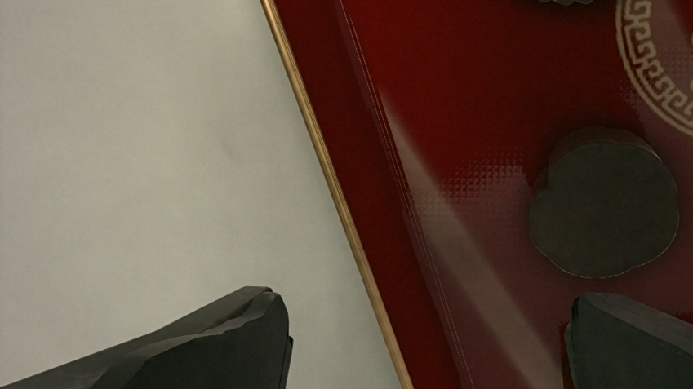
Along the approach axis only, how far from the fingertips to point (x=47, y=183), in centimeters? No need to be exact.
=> 4 cm
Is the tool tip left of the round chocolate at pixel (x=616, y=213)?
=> yes
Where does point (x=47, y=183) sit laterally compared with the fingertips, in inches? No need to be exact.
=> left: 3 in
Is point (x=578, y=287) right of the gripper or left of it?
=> right
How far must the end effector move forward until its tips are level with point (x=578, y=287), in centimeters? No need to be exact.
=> 2 cm
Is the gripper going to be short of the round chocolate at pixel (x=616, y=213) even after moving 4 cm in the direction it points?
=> no
